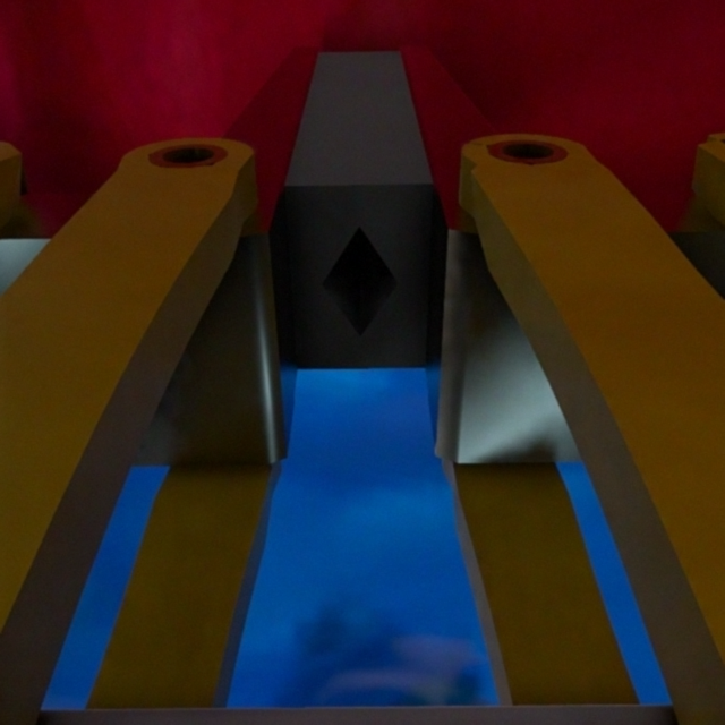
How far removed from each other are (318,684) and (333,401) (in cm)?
7.8

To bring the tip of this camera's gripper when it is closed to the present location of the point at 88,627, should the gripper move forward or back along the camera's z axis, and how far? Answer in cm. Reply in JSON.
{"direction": "forward", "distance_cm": 2.7}

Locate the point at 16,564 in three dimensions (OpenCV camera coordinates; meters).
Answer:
(-0.010, 0.006, 0.022)

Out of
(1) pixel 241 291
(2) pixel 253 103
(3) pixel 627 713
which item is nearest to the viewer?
(3) pixel 627 713

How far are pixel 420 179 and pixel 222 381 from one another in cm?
2.6

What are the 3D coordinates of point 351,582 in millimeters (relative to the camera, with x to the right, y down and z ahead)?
(-2, 46, 152)

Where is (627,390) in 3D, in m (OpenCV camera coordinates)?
(0.010, 0.001, 0.029)

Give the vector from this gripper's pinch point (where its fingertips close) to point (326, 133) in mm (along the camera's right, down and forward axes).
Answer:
(-4, 17, -45)

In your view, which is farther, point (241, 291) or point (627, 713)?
point (241, 291)

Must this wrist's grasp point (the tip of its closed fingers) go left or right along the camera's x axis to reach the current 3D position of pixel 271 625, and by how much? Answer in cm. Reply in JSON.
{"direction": "left", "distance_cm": 1.9}

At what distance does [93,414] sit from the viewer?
2.8 cm

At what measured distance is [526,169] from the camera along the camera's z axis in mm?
52

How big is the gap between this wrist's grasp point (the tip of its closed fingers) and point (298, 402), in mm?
51

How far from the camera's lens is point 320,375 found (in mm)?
122

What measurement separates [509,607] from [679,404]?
0.098ft

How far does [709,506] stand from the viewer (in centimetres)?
2.4

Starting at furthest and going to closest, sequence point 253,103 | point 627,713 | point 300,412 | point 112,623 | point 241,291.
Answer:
point 112,623, point 300,412, point 253,103, point 241,291, point 627,713

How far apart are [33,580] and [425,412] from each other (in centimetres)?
10.5

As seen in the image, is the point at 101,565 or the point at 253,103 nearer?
the point at 253,103

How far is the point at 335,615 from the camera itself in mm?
155

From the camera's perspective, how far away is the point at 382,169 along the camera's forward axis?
0.070m

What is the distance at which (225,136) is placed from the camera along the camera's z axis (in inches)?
3.06

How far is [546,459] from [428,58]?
2.88 inches

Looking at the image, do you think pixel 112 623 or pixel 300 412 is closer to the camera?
pixel 300 412

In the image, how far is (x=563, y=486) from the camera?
6.4 cm

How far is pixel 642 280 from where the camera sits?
0.037 m
